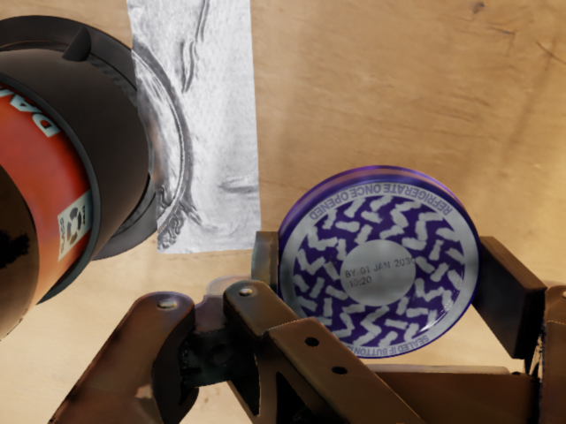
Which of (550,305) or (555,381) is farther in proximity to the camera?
(550,305)

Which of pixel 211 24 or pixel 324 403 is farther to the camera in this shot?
pixel 211 24

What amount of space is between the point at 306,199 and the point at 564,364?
0.08 meters

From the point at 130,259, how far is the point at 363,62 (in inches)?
5.37

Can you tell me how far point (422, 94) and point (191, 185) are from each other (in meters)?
0.11

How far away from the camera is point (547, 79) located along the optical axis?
0.21 metres

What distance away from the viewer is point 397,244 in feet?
0.51

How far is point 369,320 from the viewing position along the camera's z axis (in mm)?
164

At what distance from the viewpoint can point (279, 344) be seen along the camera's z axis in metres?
0.10

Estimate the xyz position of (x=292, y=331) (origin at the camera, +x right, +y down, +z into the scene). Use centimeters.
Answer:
(0.2, 2.4, 9.9)

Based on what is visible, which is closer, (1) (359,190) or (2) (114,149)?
(1) (359,190)

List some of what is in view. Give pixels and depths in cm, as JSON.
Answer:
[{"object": "black jar holder", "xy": [113, 157], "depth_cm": 16.5}]

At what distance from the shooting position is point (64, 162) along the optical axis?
0.14 meters

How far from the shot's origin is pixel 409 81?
0.679 ft

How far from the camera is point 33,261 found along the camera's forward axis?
0.395 ft

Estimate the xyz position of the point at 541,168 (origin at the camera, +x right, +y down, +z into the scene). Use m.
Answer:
(0.114, -0.019, 0.221)

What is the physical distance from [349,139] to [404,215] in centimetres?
7.3

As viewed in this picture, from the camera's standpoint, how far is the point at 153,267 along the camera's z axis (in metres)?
0.23
